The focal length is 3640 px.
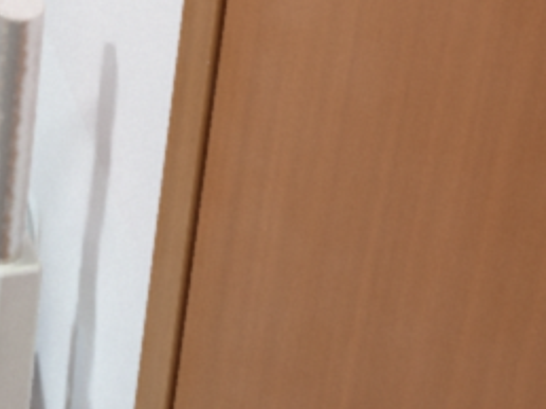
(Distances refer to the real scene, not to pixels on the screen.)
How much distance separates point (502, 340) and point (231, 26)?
0.973 ft

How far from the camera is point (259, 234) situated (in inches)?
58.40

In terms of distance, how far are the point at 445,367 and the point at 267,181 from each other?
0.649 ft

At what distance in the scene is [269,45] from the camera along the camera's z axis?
1.441 metres

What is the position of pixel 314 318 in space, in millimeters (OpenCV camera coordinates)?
(16, 45, 1426)

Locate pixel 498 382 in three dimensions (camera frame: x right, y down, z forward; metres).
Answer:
(0.076, 0.060, 1.240)

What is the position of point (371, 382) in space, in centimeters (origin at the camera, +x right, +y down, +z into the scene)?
(3.7, 6.7, 136.9)

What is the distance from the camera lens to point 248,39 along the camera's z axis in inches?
57.74

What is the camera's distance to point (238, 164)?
4.923 ft

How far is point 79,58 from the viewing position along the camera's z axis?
1.760 m

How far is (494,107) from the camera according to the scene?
3.981 feet

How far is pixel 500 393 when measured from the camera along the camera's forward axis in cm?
123.9

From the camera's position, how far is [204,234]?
1.560 meters

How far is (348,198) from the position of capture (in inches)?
53.93
